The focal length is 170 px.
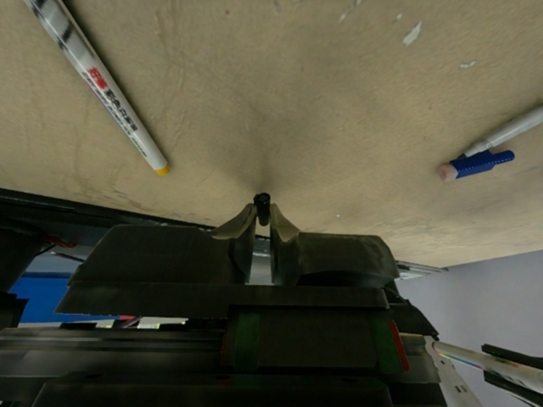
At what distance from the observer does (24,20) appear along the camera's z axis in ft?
0.221

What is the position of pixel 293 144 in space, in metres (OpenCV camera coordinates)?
(0.015, -0.042, 0.120)

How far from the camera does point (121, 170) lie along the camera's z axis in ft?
0.447

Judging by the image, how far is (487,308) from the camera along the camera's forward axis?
1.449 feet

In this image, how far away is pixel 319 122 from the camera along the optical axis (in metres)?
0.107

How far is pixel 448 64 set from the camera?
83 millimetres

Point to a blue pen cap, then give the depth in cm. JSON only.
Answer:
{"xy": [445, 173], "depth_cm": 13.5}

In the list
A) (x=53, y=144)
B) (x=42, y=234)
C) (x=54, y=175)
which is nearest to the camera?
(x=53, y=144)

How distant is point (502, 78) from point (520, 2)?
0.035 metres

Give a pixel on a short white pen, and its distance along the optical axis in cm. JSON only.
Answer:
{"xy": [491, 138], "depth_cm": 11.3}

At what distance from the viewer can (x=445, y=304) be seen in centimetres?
50.9

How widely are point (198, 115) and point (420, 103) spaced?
131 millimetres

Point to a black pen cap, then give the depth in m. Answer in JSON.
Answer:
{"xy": [260, 199], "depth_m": 0.131}

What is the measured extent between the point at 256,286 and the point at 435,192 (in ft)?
0.745

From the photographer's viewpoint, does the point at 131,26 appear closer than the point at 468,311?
Yes

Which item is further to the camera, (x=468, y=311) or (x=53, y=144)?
(x=468, y=311)

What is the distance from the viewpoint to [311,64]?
0.081m

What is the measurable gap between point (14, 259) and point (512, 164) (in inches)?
17.92

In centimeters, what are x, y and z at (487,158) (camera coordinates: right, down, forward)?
(16.1, -3.4, 12.5)

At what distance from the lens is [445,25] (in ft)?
0.235
